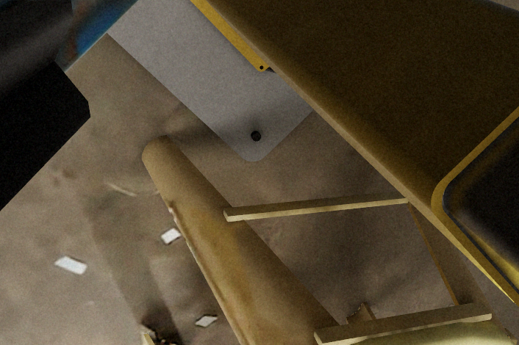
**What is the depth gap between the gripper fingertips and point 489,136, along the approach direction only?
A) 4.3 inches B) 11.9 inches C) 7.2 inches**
B

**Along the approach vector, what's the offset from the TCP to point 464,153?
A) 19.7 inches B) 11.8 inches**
B

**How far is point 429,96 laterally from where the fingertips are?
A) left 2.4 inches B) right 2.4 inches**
B

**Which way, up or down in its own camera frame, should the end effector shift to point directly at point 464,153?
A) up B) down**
B

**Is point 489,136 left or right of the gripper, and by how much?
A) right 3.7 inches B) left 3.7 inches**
A

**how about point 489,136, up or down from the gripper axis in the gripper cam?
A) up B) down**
B

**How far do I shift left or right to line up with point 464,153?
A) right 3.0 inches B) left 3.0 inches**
A

